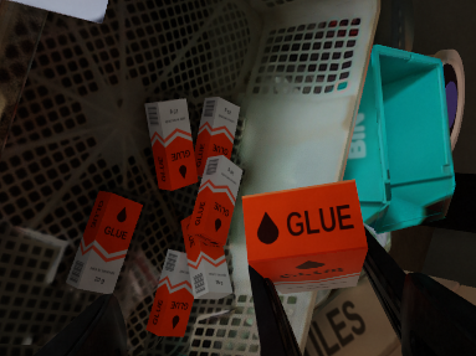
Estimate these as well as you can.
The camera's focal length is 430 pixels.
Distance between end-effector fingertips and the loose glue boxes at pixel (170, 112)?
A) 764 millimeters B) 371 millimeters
B)
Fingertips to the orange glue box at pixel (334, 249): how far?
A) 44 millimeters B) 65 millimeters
A)
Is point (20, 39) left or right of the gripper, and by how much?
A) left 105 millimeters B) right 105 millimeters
A)
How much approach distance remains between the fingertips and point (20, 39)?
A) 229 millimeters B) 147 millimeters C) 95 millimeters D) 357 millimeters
B)
